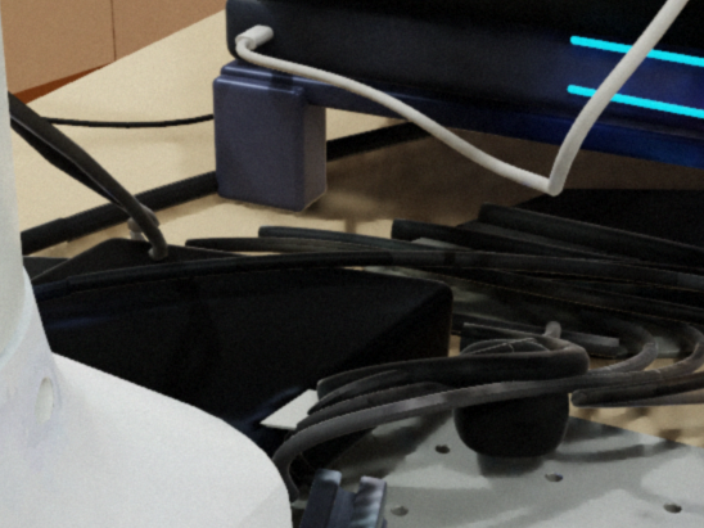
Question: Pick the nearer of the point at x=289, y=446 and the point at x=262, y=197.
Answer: the point at x=289, y=446

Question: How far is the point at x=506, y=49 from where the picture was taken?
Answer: approximately 24.8 inches

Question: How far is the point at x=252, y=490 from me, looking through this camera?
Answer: approximately 12.5 inches

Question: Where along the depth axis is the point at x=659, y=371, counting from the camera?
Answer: approximately 19.8 inches

